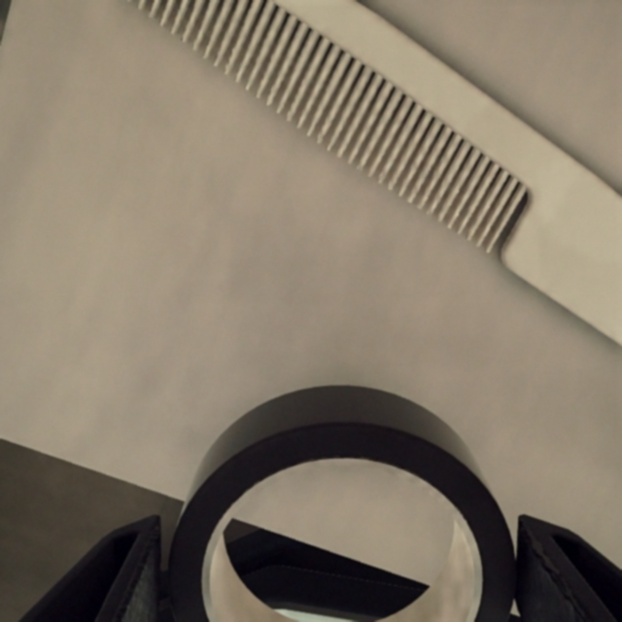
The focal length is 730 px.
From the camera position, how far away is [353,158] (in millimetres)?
154

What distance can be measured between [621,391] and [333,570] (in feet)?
1.42

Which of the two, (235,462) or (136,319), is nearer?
(235,462)

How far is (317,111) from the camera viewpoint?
151 mm

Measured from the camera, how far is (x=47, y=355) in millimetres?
169

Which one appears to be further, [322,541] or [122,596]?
[322,541]

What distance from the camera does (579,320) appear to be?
168mm

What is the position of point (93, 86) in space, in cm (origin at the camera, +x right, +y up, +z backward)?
(-4.5, 4.7, -15.1)

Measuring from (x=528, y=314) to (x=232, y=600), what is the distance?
91mm

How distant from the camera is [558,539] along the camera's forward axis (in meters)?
0.11

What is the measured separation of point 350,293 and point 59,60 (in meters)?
0.08

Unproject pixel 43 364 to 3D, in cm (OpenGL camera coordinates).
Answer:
(-6.3, -1.3, -17.0)

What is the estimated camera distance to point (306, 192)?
0.16 m

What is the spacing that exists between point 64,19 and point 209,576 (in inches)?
4.37

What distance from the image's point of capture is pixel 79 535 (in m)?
0.76

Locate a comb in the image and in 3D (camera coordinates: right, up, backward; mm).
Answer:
(570, 218), at (56, 20, -156)

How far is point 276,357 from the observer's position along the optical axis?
170 millimetres

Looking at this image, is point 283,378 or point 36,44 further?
point 283,378
